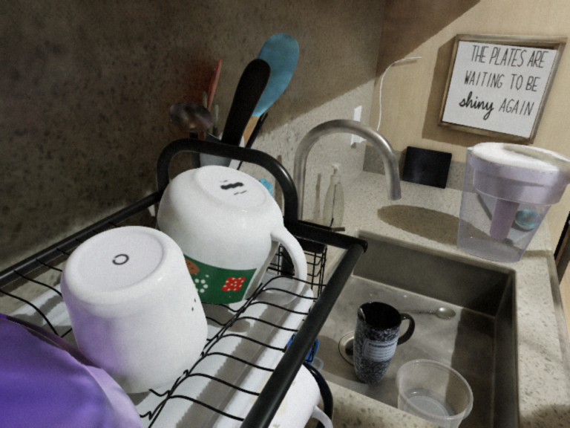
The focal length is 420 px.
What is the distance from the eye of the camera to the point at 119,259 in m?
0.279

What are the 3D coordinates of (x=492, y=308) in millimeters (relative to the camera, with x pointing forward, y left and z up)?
(1065, -526, -240)

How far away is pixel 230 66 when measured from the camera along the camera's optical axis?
63.1 cm

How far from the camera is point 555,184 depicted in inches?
35.48

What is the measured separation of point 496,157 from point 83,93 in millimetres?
845

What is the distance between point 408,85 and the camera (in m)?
1.372

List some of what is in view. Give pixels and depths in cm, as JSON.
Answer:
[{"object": "speckled drinkware", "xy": [378, 322], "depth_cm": 88.9}, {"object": "black dish rack", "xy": [259, 418], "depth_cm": 23.2}, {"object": "black utensil", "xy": [251, 85], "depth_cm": 39.4}, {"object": "white cup", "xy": [112, 310], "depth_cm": 25.3}, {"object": "pitcher", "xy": [496, 218], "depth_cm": 97.8}, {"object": "steel ladle", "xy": [194, 117], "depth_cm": 45.9}]

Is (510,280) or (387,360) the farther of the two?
(510,280)

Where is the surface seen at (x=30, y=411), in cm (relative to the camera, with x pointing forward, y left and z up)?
(20.0, 12.1, -9.4)

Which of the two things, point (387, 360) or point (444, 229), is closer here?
point (387, 360)

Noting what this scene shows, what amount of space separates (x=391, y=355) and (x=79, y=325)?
0.699 meters

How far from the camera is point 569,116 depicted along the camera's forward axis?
1214 millimetres

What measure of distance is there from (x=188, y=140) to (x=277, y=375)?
28.0cm

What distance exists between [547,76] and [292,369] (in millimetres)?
1262

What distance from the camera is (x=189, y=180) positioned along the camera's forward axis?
359mm

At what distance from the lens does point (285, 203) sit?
0.432 m

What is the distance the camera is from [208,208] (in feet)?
1.116

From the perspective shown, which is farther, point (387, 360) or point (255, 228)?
point (387, 360)
